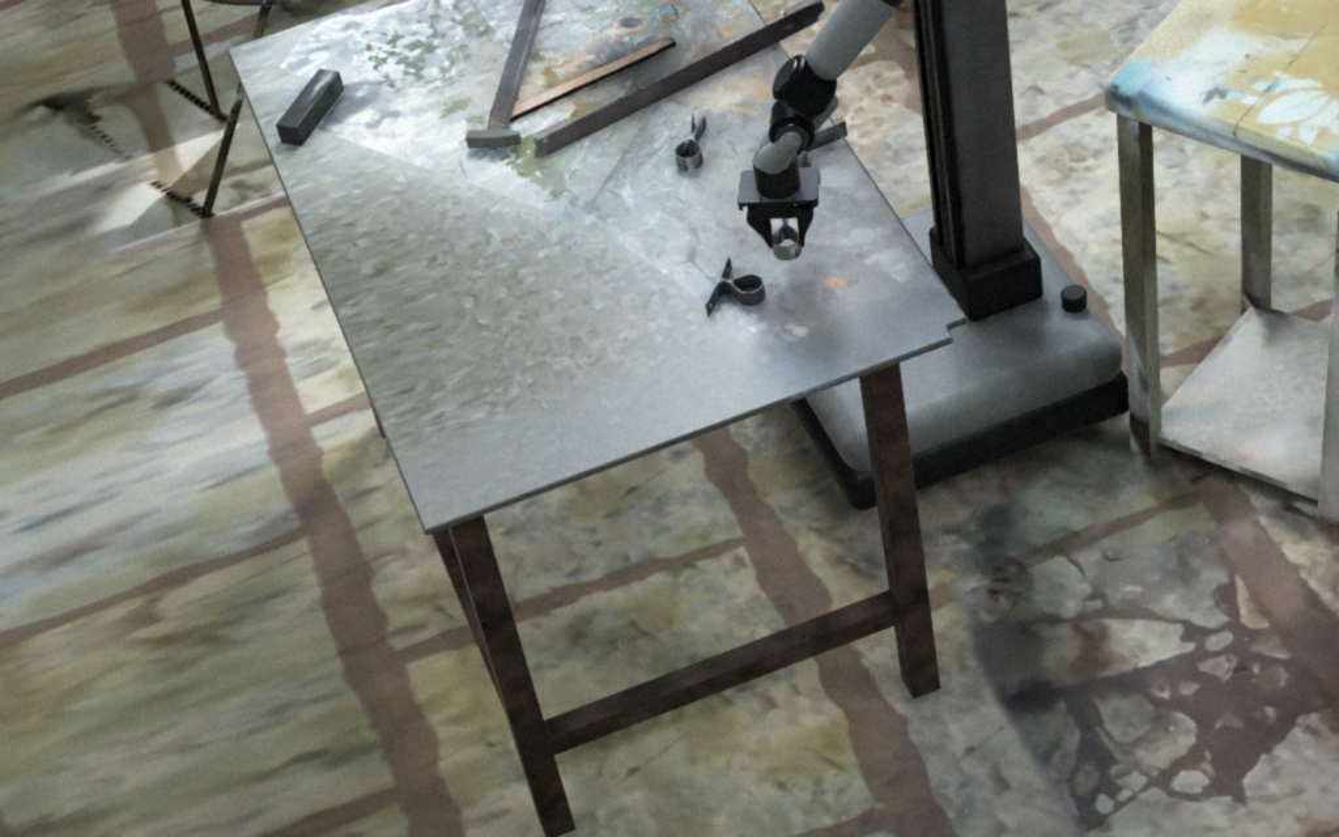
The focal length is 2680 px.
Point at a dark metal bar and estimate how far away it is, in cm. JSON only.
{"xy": [508, 92], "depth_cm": 385.6}
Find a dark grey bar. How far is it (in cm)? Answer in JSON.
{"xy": [305, 124], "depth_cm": 387.3}
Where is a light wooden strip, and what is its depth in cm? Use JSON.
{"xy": [658, 47], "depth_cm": 390.0}
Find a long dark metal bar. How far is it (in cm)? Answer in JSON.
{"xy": [577, 132], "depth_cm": 378.4}
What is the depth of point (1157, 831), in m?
3.753
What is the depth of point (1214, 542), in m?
4.107
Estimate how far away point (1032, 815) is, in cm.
380.3
